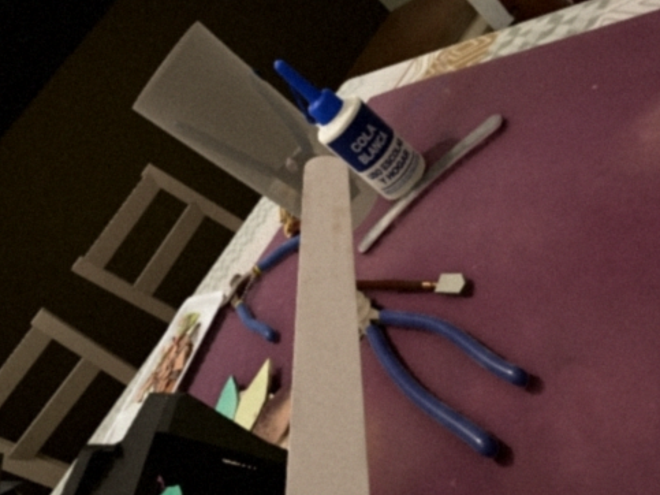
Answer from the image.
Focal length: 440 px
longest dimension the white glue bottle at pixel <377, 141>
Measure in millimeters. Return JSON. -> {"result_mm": 101}
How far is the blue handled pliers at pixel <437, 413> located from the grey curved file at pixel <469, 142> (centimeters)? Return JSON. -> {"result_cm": 23.7}
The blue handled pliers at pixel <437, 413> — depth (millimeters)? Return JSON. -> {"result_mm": 246}
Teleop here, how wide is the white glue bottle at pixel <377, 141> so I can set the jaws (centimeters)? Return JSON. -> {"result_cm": 5.3}
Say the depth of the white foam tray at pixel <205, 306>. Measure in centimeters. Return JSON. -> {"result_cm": 70.4}
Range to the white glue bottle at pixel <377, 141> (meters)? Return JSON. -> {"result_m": 0.408}
